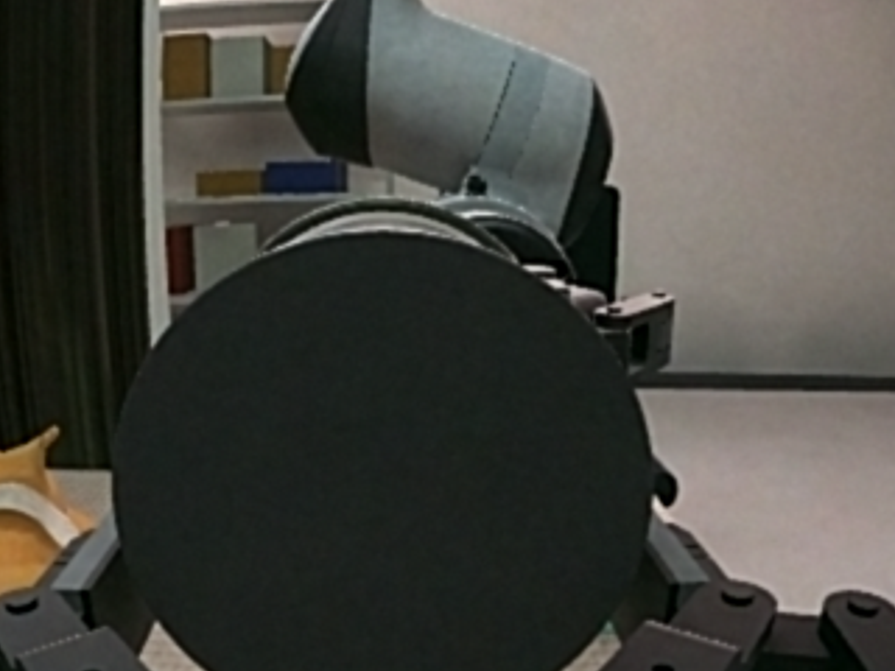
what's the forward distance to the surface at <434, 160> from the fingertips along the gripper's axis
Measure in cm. About 28.2 cm.
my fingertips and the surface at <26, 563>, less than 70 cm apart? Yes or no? Yes.
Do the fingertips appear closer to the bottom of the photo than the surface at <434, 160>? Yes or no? Yes.
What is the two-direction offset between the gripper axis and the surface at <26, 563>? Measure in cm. 20.4 cm left; 12.9 cm down.
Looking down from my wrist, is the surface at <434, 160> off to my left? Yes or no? No.
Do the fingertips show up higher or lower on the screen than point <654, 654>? Higher.
